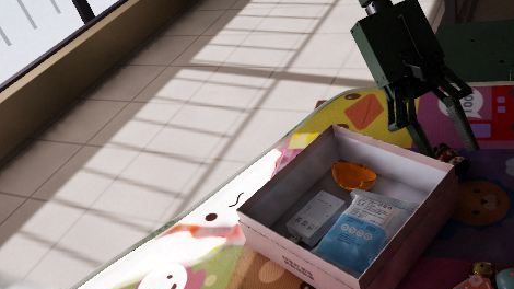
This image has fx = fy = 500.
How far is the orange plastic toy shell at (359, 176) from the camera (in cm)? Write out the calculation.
Actual size ≈ 6.2 cm
Edges: (332, 174), (376, 178)
Size in pixels = sqrt((376 - 332)^2 + (178 - 174)^2) = 44 px
Distance = focal length * actual size / size in pixels = 500 * 6.2 / 44 = 70.5 cm
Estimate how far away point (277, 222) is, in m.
0.69
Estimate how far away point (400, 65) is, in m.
0.66
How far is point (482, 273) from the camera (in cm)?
54.0
